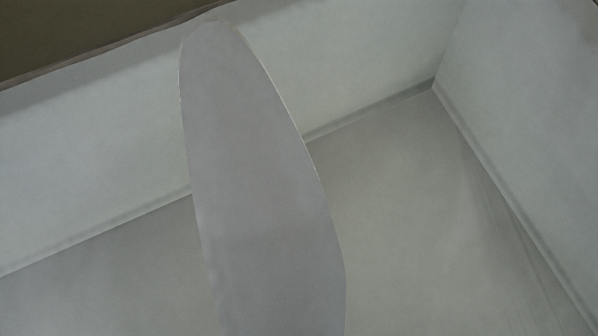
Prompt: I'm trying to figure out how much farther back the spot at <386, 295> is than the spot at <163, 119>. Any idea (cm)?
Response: ~4.5 cm

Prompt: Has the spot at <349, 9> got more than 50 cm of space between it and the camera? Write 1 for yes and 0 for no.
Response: 0

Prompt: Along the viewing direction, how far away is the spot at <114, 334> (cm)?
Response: ~27.7 cm

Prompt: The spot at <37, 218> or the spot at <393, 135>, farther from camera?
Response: the spot at <393, 135>

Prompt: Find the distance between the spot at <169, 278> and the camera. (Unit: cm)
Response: ~28.7 cm

